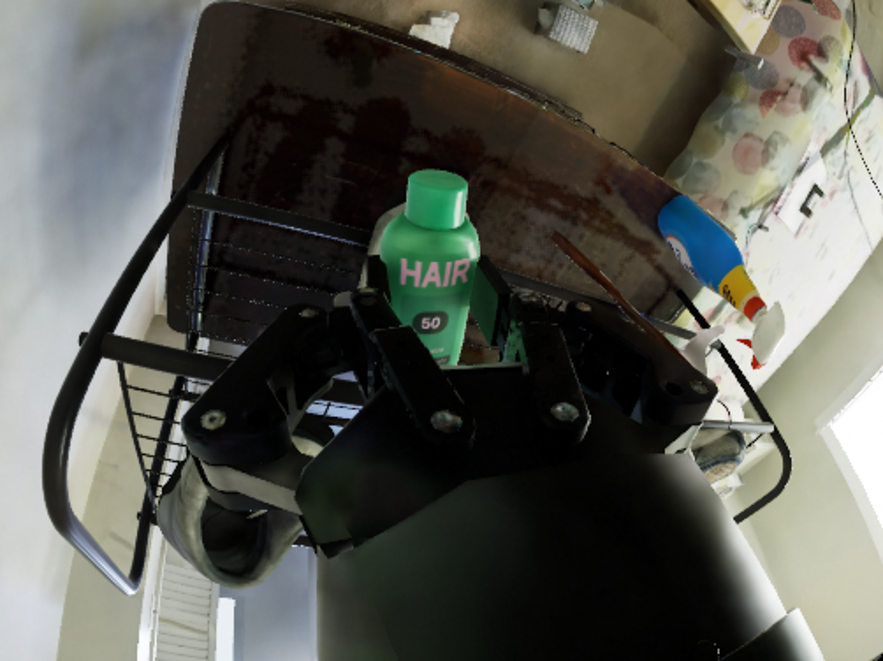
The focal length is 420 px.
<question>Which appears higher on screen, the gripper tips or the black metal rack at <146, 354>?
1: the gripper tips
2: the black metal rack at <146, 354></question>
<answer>1</answer>
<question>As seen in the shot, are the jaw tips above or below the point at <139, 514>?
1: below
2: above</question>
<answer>2</answer>
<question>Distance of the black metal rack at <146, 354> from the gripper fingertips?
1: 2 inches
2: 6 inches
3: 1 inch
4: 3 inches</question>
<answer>2</answer>
